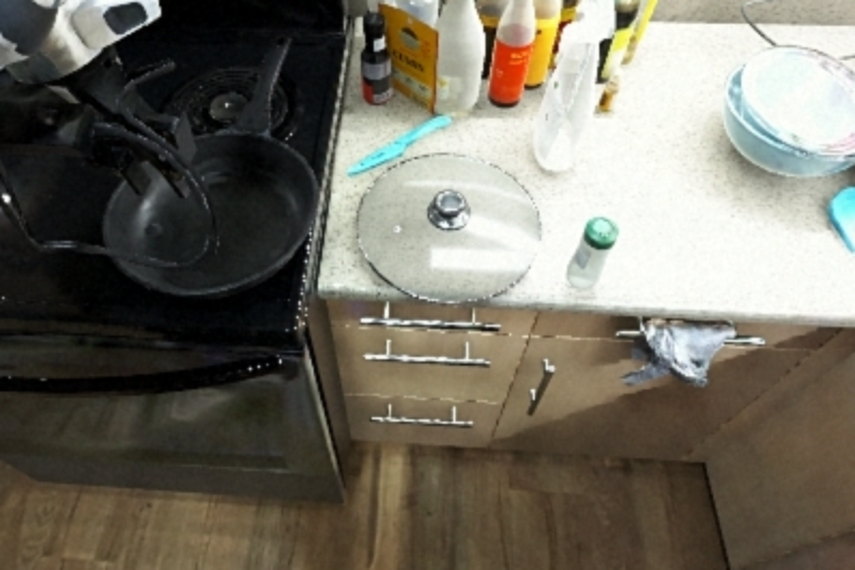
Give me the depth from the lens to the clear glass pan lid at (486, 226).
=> 871 mm
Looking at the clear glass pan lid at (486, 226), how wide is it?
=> 262 mm
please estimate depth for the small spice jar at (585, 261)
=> 790 mm
